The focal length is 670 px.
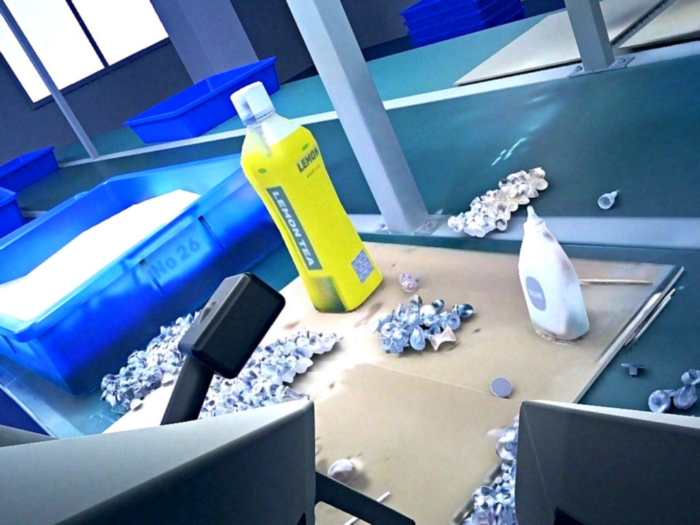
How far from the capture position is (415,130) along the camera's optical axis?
114.3 centimetres

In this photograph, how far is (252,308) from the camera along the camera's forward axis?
0.913 feet

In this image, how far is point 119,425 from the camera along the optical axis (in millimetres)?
660

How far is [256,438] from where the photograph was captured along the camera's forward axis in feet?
0.127

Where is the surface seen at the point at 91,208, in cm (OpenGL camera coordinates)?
(-51.9, 10.8, -134.8)

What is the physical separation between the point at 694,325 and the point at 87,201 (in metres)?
1.182

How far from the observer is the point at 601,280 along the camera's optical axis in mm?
519

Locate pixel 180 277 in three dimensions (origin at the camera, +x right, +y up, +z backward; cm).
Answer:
(-21.4, -1.8, -84.4)

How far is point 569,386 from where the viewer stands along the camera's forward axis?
43.7 centimetres

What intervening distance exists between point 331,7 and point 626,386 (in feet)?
1.501

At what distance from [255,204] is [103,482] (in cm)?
90.4

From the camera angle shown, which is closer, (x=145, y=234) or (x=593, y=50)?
(x=593, y=50)

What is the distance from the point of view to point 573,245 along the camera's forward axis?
0.600m

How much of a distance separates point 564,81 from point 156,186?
28.47 inches

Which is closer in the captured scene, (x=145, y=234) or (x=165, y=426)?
(x=165, y=426)

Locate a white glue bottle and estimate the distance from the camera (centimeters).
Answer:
[550, 299], 46.4 centimeters

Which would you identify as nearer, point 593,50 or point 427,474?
point 427,474

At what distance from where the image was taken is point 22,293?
1.211 meters

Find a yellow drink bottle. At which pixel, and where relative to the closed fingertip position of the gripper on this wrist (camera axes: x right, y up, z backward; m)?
(320,217), offset (-0.036, 0.065, -0.546)
